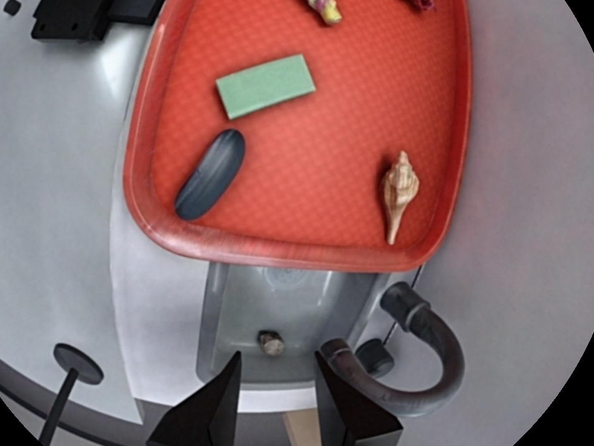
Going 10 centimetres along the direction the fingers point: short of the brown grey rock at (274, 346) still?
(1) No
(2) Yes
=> 2
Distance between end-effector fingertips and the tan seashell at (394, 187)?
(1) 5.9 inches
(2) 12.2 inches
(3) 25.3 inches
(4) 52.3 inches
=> 1
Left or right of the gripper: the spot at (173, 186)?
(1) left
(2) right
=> 1
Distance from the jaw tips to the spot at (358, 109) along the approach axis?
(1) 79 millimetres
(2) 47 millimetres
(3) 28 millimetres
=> 3
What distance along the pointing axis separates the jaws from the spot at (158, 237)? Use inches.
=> 0.5 inches
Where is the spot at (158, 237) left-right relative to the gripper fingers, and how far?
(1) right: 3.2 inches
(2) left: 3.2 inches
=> 2
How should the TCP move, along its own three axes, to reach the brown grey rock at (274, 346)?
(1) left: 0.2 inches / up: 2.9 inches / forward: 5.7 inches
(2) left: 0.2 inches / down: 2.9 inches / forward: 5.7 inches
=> 2
